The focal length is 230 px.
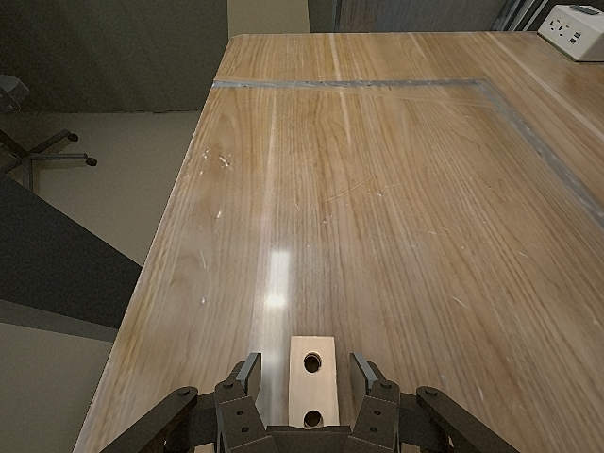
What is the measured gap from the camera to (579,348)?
0.592 ft

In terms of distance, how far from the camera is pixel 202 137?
323 millimetres

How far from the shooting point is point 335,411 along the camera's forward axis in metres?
0.137

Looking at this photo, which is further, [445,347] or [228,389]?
[445,347]

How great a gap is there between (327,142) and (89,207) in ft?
5.416

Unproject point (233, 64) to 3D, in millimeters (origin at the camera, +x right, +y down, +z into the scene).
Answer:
(-128, -304, 439)

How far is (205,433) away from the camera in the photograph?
0.100 m

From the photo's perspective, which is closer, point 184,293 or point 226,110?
point 184,293

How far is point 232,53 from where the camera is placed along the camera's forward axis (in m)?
0.465

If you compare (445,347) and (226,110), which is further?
(226,110)

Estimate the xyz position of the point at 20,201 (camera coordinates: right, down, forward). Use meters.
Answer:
(-0.386, -0.034, 0.321)

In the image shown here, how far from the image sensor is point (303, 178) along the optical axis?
0.279 metres

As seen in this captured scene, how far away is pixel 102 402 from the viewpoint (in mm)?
164

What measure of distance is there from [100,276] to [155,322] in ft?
1.198

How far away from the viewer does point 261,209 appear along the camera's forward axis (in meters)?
0.255

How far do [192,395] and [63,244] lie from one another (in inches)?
17.23

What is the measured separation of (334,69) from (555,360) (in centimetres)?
48.0
